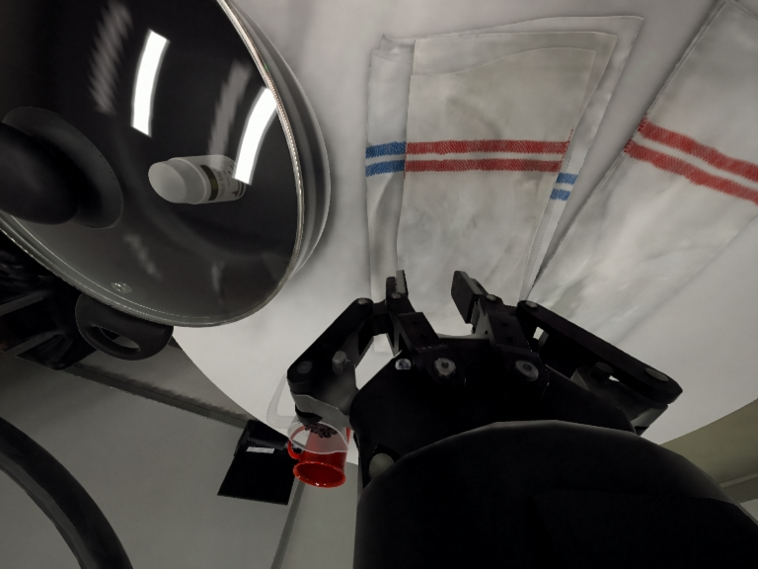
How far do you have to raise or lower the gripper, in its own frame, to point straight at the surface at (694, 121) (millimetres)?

Move the gripper 112 mm up.

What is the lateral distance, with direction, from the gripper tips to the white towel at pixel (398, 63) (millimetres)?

It comes to 24 mm to the left.

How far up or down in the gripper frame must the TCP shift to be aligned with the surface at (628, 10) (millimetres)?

Shift 178 mm up.

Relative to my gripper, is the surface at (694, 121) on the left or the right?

Hmm, right.

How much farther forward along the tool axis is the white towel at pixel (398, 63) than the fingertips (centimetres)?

9.3 cm.

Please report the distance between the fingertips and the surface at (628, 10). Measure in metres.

The surface at (628, 10) is 0.243 m away.

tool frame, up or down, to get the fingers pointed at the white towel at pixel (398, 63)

Shift up.

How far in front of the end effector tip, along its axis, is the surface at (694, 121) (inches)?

About 3.1 in, forward only.

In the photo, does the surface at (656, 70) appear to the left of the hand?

no

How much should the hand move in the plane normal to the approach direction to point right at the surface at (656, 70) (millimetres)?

Go 177 mm to the right and 145 mm up.

